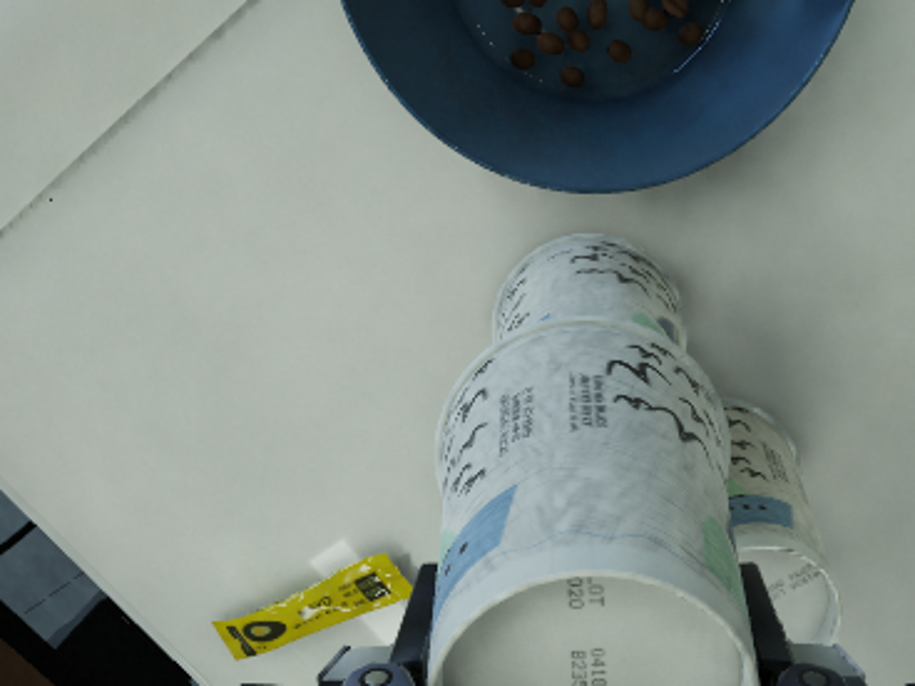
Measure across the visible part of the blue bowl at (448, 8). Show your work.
True span ≈ 15.6 cm
Opposite edges: (363, 52), (829, 52)
Span in pixels = 829 − 363 = 466 px
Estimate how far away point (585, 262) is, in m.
0.339
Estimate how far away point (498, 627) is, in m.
0.156
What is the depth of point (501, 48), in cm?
34.0
